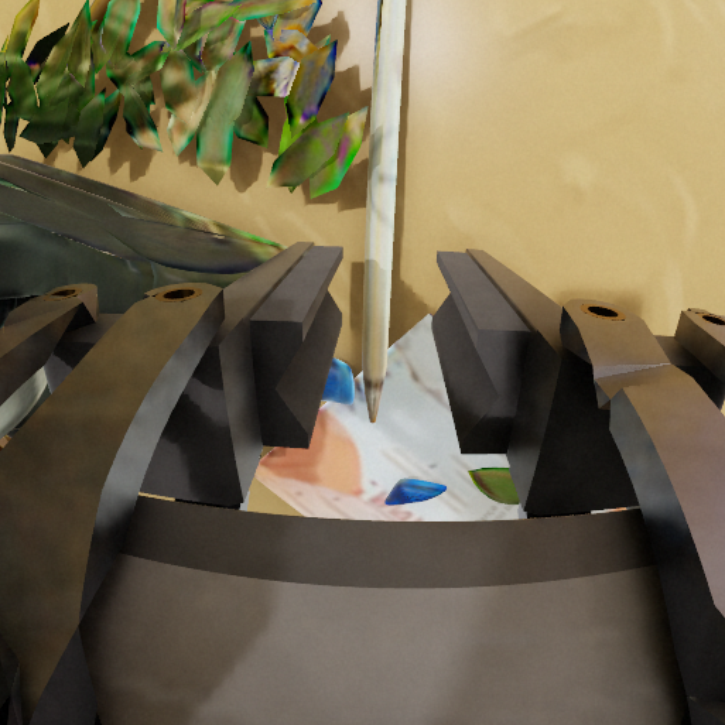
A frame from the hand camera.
the small blue scrap near x=423, y=489 ↔ the green leaf cuttings near x=308, y=77 distance: 13.9 cm.
the white writing utensil near x=372, y=298 ↔ the surface at x=249, y=233 distance: 4.8 cm.
the surface at x=445, y=454 ↔ the surface at x=113, y=662 distance: 14.9 cm.
the surface at x=322, y=354 ↔ the surface at x=101, y=115 distance: 11.5 cm.
